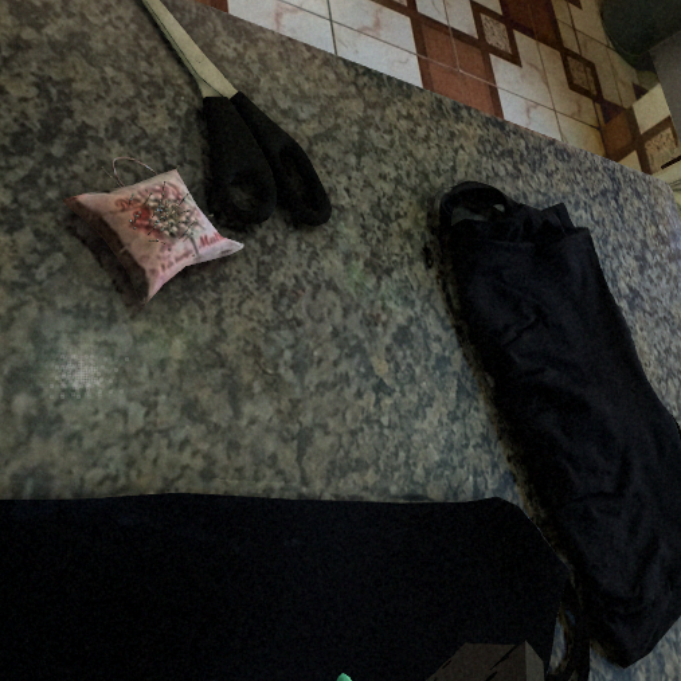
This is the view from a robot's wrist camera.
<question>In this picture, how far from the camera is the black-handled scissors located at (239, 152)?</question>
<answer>~40.0 cm.</answer>
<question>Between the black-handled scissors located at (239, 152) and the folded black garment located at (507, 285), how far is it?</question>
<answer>~23.0 cm.</answer>
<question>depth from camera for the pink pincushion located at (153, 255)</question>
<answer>~33.7 cm.</answer>
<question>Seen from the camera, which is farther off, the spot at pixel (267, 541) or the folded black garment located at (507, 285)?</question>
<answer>The folded black garment located at (507, 285).</answer>
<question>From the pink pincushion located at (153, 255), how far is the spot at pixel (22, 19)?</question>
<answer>~16.0 cm.</answer>
